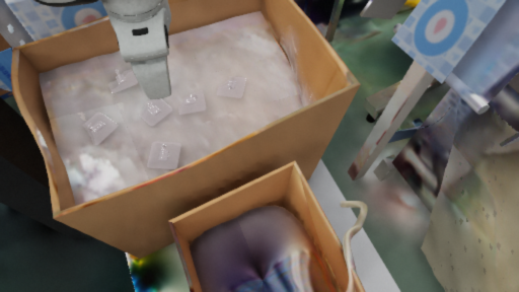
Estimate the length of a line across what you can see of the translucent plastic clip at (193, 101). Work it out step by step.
Real size ≈ 5.2 cm
Opposite edges: (180, 104), (204, 100)
Apparent size = sqrt((204 - 180)^2 + (104 - 100)^2) = 24 px
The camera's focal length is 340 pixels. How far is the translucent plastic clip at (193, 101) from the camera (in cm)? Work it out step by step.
Distance = focal length * real size / apparent size = 340 * 5.2 / 24 = 73.7 cm
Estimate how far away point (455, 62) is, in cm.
45.2
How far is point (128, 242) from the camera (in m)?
0.726
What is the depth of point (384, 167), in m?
1.407
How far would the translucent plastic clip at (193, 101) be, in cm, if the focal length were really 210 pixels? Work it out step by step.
Distance = focal length * real size / apparent size = 210 * 5.2 / 24 = 45.5 cm
